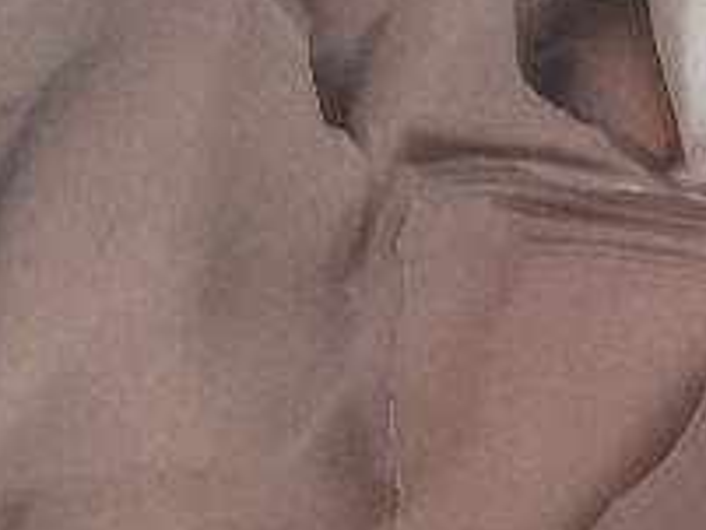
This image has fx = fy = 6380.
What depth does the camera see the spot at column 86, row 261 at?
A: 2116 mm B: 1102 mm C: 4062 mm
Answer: B: 1102 mm
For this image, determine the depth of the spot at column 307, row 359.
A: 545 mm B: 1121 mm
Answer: B: 1121 mm
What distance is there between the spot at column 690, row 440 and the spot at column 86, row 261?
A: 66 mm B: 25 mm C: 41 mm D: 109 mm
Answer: D: 109 mm
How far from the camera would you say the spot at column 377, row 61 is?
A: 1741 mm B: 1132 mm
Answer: B: 1132 mm
